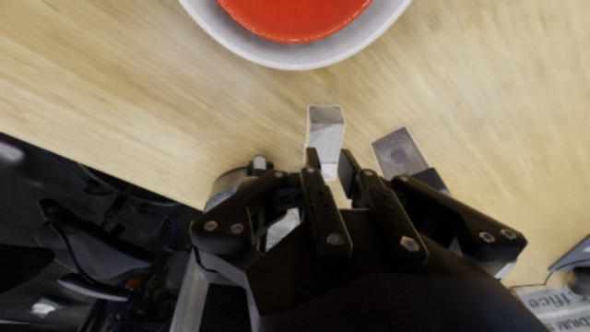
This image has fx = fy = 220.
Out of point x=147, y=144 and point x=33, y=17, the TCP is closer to point x=147, y=144.
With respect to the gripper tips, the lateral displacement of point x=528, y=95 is 21.2 centimeters to the right.
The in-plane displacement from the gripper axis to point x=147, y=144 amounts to 20.6 centimeters to the left and 2.5 centimeters down.
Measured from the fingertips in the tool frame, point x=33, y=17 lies 23.7 centimeters to the left, 10.0 centimeters up and 5.7 centimeters forward.
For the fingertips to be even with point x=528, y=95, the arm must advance 7.3 centimeters.
